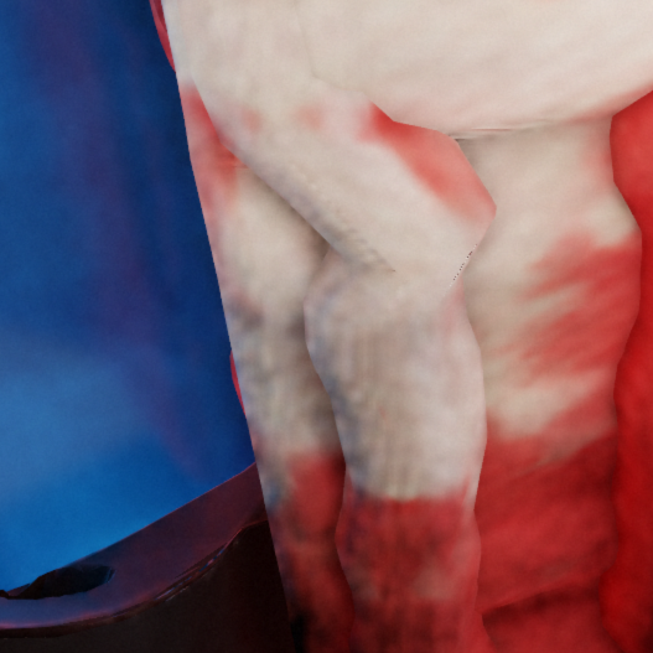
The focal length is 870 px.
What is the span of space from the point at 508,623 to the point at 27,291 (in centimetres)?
17.0

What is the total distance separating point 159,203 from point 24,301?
0.041 meters

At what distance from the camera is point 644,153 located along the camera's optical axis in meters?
0.063

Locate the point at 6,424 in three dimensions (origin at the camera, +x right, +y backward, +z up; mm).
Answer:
(-82, -241, -25)

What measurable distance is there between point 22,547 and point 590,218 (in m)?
0.232

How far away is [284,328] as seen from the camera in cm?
6.7

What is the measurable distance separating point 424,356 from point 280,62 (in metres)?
0.023

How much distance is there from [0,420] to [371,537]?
0.189 metres

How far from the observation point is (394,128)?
5.7 cm

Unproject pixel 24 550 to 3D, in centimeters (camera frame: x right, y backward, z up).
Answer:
(-8.4, -26.1, -6.3)

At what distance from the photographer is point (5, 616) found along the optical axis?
64 mm

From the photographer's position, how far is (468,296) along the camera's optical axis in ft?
0.220

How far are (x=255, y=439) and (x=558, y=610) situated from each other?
0.039 m

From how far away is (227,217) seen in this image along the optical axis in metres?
0.065

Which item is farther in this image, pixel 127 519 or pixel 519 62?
pixel 127 519

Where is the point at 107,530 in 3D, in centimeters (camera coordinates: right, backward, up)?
(-6.5, -27.4, -6.1)

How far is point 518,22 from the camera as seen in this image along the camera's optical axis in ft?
0.173

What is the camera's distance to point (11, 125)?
0.208 m

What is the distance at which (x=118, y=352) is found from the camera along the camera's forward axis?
0.819 ft

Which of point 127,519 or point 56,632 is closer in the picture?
point 56,632
